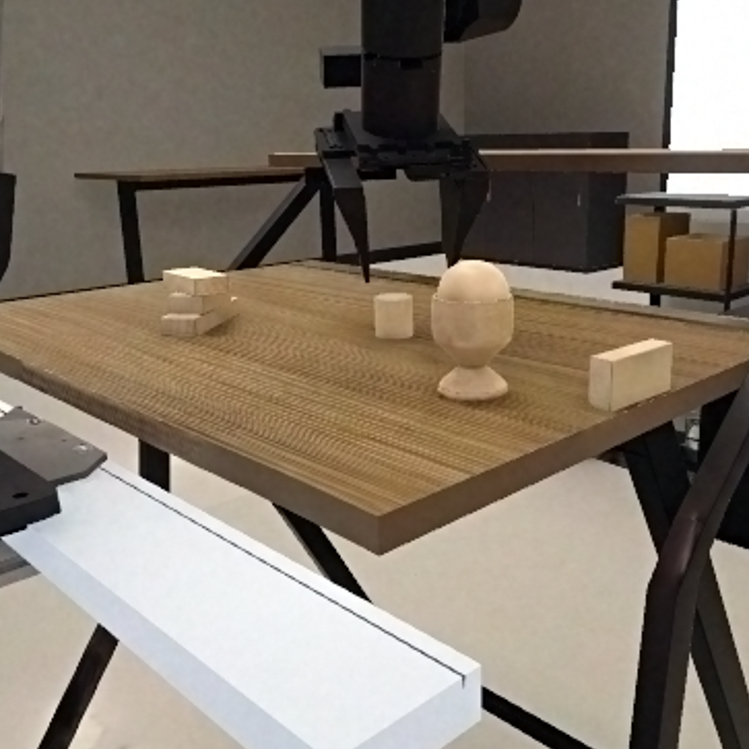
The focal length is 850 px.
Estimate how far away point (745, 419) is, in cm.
54.6
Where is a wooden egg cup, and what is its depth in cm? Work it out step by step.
Location: (487, 322)
Edge pixels: (472, 303), (472, 400)
Size in pixels = 400 - 303 = 97 px
True size ≈ 5.7 cm
Distance from the camera = focal length × true size / size in pixels = 850 × 5.7 / 97 = 49.9 cm
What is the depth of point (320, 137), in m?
0.641
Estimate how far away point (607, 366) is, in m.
0.459
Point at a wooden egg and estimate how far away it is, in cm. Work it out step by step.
Location: (477, 281)
Edge pixels: (440, 281), (505, 281)
Size in pixels = 505 - 440 = 65 px
True size ≈ 3.7 cm
Distance from the camera = focal length × true size / size in pixels = 850 × 3.7 / 65 = 48.4 cm
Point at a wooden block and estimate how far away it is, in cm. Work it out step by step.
Location: (650, 376)
Edge pixels: (622, 346), (638, 402)
Size in pixels = √((638 - 622)² + (402 - 346)²) = 58 px
True size ≈ 3.3 cm
Distance from the camera = focal length × true size / size in pixels = 850 × 3.3 / 58 = 48.4 cm
